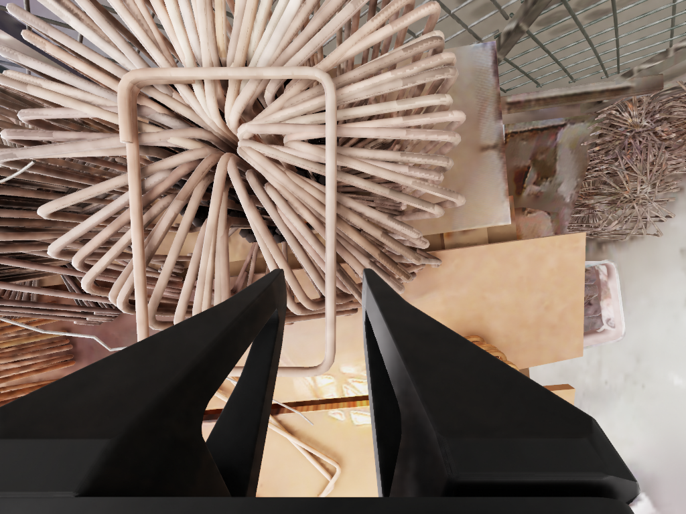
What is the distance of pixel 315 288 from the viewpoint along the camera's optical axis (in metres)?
0.34

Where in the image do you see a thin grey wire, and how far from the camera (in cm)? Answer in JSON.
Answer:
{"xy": [15, 322], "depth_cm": 21.1}

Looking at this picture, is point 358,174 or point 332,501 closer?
point 332,501

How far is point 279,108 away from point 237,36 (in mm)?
38

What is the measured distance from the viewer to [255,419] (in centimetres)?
8.0

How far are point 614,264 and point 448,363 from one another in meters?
1.57

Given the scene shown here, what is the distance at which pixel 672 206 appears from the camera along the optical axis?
1332 millimetres

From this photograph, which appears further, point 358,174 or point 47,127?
point 358,174

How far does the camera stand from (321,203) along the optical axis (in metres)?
0.15

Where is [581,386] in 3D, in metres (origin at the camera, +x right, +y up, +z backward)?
(1.083, -0.589, -1.401)

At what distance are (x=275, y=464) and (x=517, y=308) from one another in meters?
0.34

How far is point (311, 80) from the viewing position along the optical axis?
0.15 m

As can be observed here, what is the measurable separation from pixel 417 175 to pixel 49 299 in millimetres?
427

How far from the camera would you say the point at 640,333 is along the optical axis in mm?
1379

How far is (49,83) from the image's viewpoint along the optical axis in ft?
0.49

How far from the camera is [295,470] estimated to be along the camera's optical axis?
0.36 metres

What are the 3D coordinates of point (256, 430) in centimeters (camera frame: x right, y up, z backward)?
(-2.2, -4.5, -7.9)

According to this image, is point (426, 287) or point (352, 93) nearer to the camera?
point (352, 93)
